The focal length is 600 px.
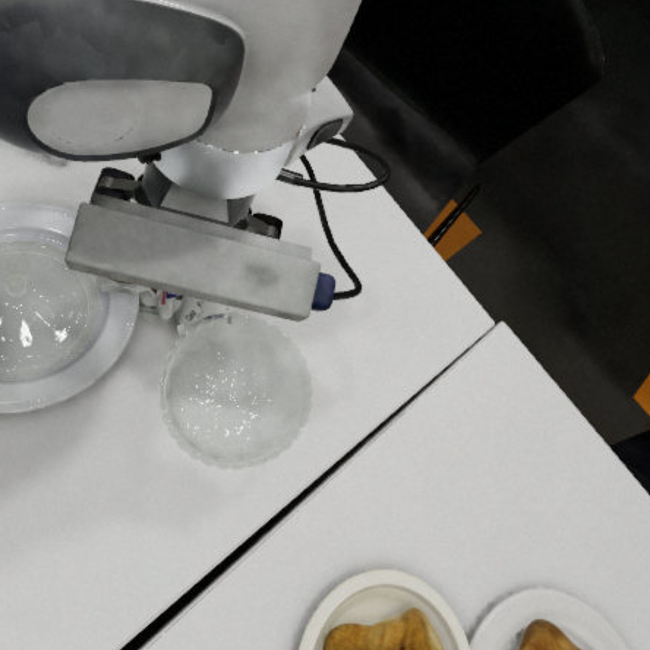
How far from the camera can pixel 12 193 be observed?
1.739 ft

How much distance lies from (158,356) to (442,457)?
0.927ft

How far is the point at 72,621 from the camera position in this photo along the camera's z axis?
1.444 feet

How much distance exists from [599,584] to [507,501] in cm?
11.2

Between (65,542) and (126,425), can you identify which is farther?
(126,425)

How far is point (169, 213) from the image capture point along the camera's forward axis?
12.71 inches

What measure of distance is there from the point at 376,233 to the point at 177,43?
46.9 cm

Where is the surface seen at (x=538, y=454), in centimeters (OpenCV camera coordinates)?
(21.5, 12.7, 62.8)

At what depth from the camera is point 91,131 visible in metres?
0.223

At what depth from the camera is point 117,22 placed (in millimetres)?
191

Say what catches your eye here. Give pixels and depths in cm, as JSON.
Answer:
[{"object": "clear round dishware", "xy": [2, 315], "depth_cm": 45.6}, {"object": "glass bowl", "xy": [221, 397], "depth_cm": 52.8}, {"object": "white plate", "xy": [9, 397], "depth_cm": 46.3}]

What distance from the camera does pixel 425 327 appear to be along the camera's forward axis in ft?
2.089

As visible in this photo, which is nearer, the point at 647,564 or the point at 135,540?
the point at 135,540

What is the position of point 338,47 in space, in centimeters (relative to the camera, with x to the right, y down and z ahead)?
(0.6, -12.9, 26.2)

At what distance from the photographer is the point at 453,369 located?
63.0 cm

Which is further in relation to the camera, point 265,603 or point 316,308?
point 265,603

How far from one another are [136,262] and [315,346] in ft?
0.957

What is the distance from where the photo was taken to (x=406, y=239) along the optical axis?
672 millimetres
